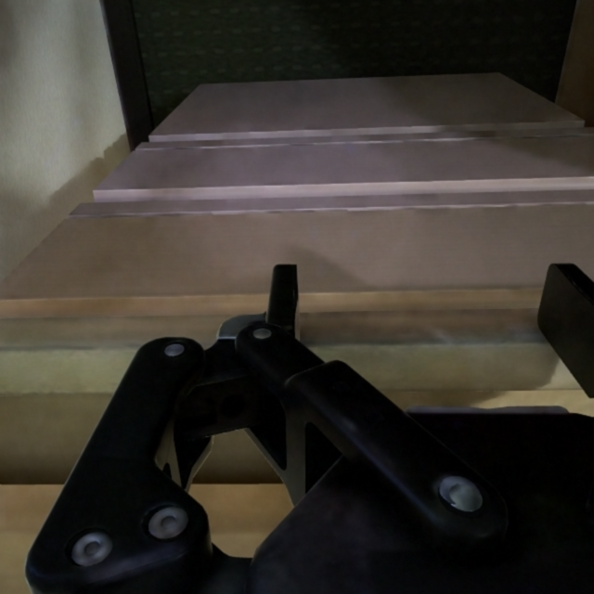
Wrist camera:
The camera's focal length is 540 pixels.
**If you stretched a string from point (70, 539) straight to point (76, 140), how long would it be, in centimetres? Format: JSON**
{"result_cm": 56.5}

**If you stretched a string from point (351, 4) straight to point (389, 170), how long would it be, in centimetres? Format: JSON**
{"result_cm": 45.5}

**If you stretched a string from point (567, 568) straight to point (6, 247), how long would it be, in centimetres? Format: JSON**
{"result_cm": 46.1}

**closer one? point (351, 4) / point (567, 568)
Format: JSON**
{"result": "point (567, 568)"}

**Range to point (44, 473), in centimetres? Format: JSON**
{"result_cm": 20.1}

